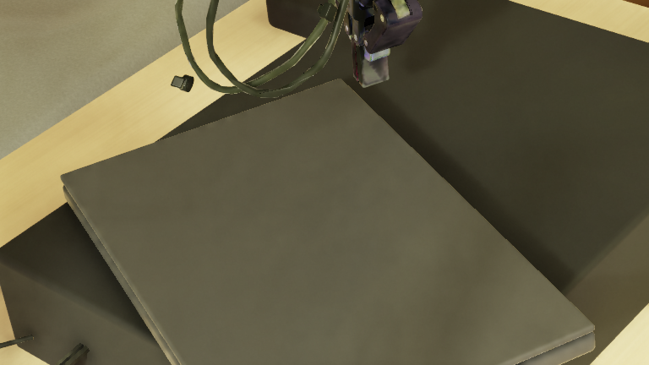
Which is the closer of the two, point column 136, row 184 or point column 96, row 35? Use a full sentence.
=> Between point column 136, row 184 and point column 96, row 35, the one closer to the camera is point column 136, row 184.
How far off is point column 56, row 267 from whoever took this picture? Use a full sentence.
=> Seen from the camera, point column 56, row 267 lies at a depth of 1.07m.
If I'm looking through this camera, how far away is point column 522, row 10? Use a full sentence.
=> The range from the camera to point column 522, row 10 is 1.29m.
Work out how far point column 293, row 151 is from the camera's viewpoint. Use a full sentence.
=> Relative to the camera, point column 293, row 151 sits at a depth of 1.12m.
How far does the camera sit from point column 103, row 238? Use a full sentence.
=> The z-distance from the camera to point column 103, row 238 is 1.06m.
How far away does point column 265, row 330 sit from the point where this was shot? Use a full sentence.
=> Looking through the camera, point column 265, row 330 is about 0.96m away.
